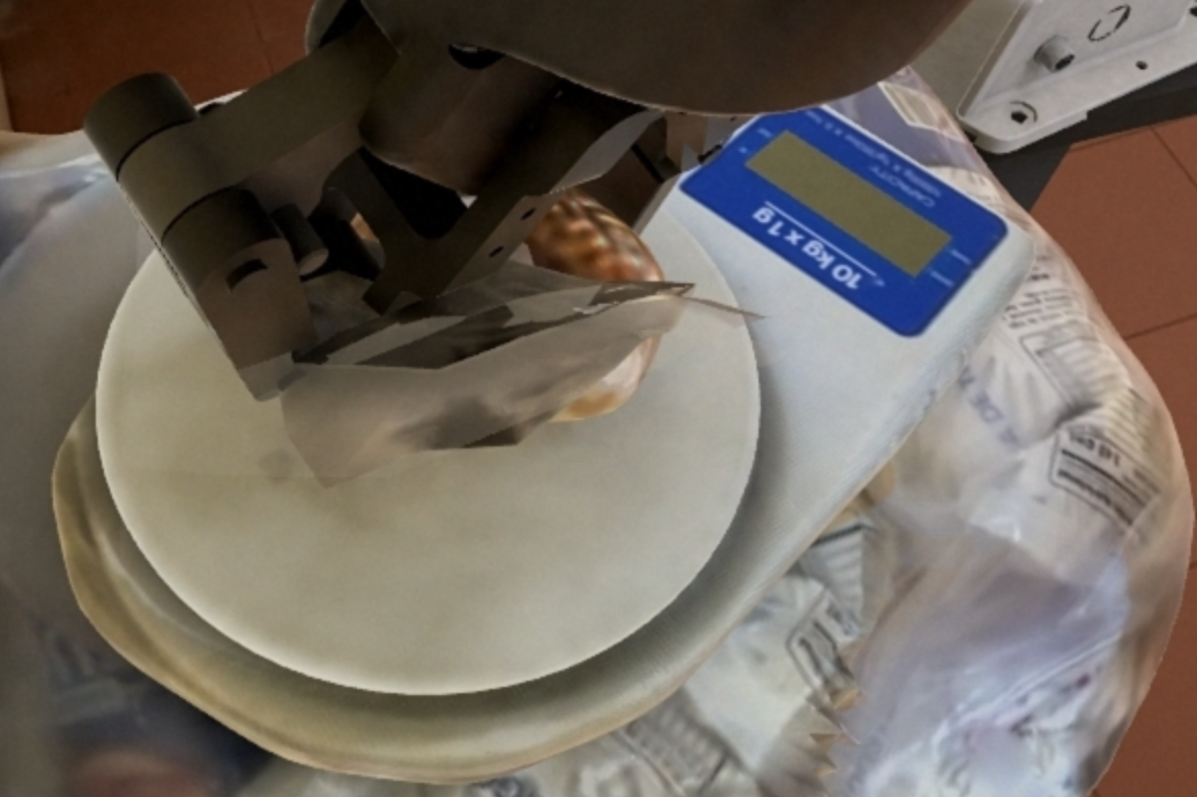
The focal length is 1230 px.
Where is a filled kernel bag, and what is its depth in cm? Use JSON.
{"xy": [321, 455], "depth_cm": 14.6}
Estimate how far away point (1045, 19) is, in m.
0.577
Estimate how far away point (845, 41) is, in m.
0.115
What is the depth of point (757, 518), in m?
0.261
